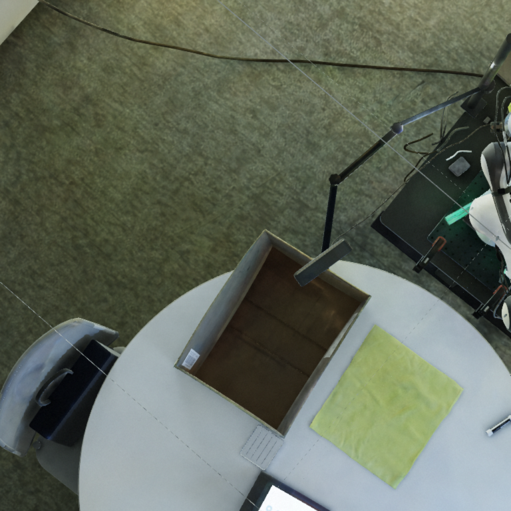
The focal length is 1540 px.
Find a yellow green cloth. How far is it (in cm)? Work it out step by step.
Location: (388, 456)
Opposite edges: (350, 457), (420, 357)
Apparent size = sqrt((420 - 350)**2 + (457 - 357)**2) = 122 px
Real size ~ 35.9 cm
Depth = focal length * real size / apparent size = 1540 * 35.9 / 122 = 453.2 cm
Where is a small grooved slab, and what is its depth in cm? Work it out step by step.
Location: (261, 453)
Opposite edges: (251, 462), (271, 432)
Apparent size = sqrt((271 - 251)**2 + (462 - 432)**2) = 36 px
Real size ~ 10.5 cm
Depth = focal length * real size / apparent size = 1540 * 10.5 / 36 = 449.2 cm
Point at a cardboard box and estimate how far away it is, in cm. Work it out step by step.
Location: (284, 343)
Opposite edges: (215, 297), (326, 366)
Apparent size = sqrt((326 - 215)**2 + (366 - 297)**2) = 131 px
Real size ~ 36.6 cm
Depth = focal length * real size / apparent size = 1540 * 36.6 / 131 = 430.3 cm
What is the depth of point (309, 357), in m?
4.51
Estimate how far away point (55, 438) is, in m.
4.56
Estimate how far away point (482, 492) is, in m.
4.48
